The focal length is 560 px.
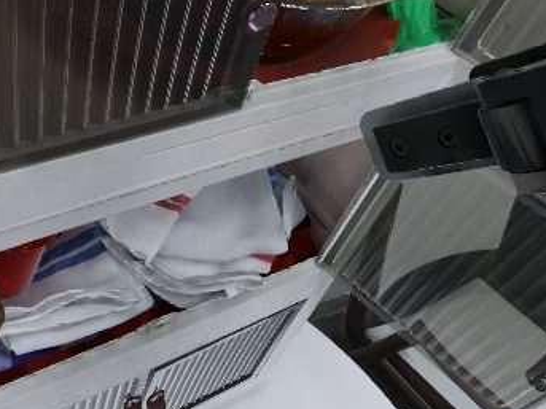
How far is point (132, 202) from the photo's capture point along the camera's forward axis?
1.045 ft

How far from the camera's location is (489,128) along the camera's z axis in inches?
5.24

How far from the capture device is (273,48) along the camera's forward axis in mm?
381

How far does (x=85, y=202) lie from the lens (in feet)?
0.951

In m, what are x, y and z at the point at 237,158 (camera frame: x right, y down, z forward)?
(-0.027, -0.030, 0.351)

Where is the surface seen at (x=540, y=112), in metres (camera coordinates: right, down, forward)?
(0.048, -0.019, 0.124)

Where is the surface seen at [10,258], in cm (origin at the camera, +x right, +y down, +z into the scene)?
(-21.5, 4.5, 42.2)

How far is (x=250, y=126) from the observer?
33.3cm

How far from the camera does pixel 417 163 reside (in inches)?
6.56

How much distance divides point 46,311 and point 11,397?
2.71 inches

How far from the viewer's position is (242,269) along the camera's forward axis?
56.6cm

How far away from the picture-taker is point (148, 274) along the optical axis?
1.737 ft

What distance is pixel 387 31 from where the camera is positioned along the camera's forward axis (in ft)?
1.402
